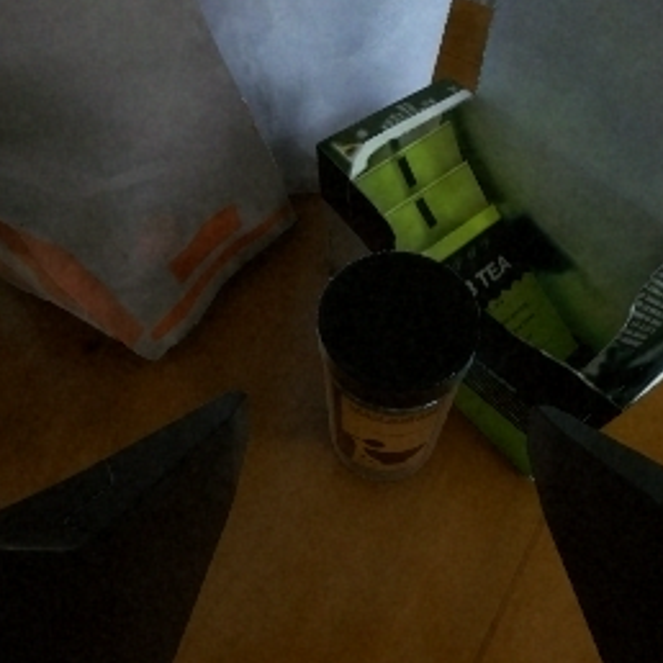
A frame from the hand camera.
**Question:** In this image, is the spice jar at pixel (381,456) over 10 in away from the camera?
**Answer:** No

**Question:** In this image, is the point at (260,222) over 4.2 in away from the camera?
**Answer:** Yes

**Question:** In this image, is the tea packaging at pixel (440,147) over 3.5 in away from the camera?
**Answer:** Yes

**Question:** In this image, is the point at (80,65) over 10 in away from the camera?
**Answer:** No

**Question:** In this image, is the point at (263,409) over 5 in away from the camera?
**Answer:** Yes

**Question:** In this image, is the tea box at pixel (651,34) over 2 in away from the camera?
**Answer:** Yes

